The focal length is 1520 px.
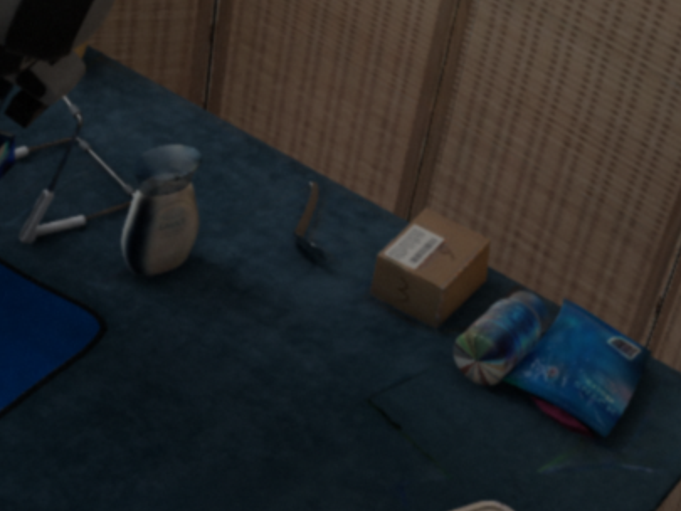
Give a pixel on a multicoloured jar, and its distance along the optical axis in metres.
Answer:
(488, 365), 1.605 metres

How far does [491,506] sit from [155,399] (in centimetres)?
36.7

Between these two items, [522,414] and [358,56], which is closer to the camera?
[522,414]

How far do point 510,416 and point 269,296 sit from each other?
0.996ft

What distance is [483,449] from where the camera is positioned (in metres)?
1.56

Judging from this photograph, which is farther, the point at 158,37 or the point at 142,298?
the point at 158,37

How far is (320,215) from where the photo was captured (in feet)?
6.00

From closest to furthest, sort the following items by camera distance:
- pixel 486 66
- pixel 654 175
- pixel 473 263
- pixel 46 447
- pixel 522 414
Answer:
1. pixel 46 447
2. pixel 522 414
3. pixel 473 263
4. pixel 654 175
5. pixel 486 66

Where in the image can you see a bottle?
[157, 227]

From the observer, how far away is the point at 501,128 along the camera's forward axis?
2.46 meters

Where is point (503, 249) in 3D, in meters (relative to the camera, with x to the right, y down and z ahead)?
(0.277, -0.010, 2.563)

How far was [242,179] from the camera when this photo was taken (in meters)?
1.86

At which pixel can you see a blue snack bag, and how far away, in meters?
[584,367], 1.609 meters

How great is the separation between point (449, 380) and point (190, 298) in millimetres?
300

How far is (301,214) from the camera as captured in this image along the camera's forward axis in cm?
182.6

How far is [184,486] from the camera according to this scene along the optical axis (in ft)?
4.81

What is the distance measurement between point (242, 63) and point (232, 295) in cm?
119.0

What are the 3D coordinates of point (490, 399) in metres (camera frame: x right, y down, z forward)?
(0.160, 0.154, 1.618)

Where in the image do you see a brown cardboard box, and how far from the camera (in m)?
(429, 244), 1.711 m

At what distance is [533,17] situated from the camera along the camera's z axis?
2.33 m

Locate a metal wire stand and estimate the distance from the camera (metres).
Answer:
(29, 237), 1.709 metres

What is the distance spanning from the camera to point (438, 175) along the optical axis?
102.48 inches
